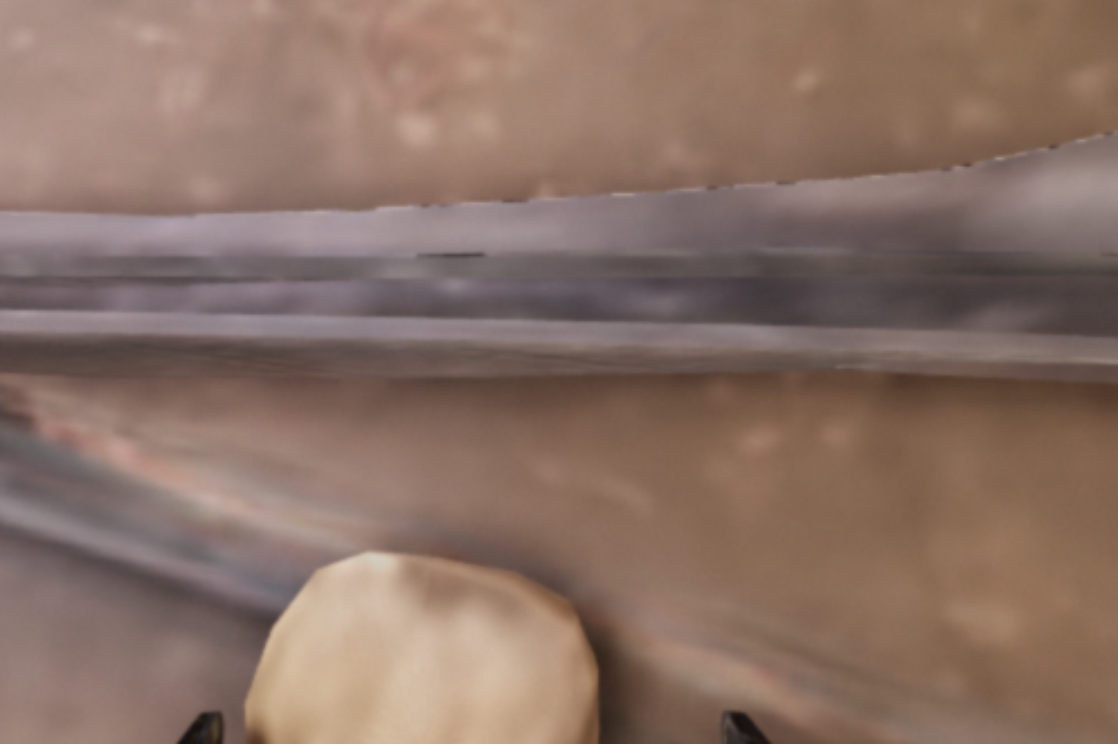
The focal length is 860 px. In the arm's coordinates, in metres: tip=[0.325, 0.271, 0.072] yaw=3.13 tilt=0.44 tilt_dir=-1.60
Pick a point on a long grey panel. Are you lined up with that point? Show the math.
Long grey panel: at (1026, 286)
Where the gripper would land: (468, 659)
Error right in the image: about 0.078 m
Error up in the image: about 0.062 m
Image right, in the arm's axes = (cos(yaw), sin(yaw)) = (cos(3.13), sin(3.13)) = (-1.000, 0.012)
Image up, in the arm's axes = (-sin(yaw), cos(yaw)) = (-0.012, -1.000)
Move = error right * image right + error up * image up = 0.078 * (-1.000, 0.012) + 0.062 * (-0.012, -1.000) = (-0.079, -0.061) m
Goal = tip + move = (0.325, 0.271) + (-0.079, -0.061) = (0.246, 0.210) m
Distance to move = sqrt((-0.079)^2 + (-0.061)^2) = 0.100 m
Lined up (within 0.02 m)? 0.100 >= 0.02, so no
